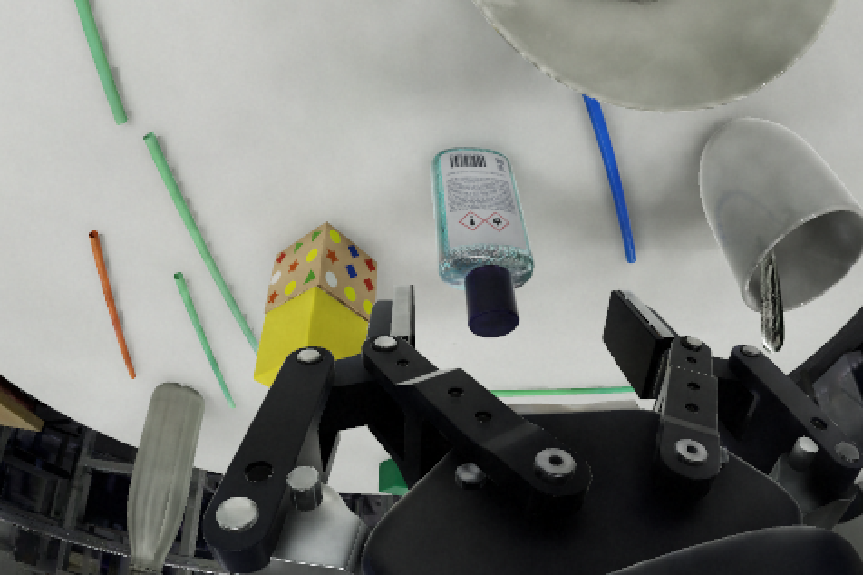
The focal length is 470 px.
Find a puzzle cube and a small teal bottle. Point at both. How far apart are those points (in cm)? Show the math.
Puzzle cube: pixel (339, 272), depth ≈ 30.0 cm
Small teal bottle: pixel (477, 218), depth ≈ 22.3 cm
Difference across the image ≈ 7.8 cm
Depth difference = 30.0 − 22.3 = 7.7 cm
Straight-line distance = √(difference across the image² + depth difference²) = √(7.8² + 7.7²) = 11.0 cm
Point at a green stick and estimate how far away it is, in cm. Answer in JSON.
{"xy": [169, 185], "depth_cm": 27.3}
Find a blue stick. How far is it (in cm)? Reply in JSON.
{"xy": [630, 249], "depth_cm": 31.5}
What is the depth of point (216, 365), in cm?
46.8
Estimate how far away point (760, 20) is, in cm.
12.4
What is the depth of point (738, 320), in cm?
39.9
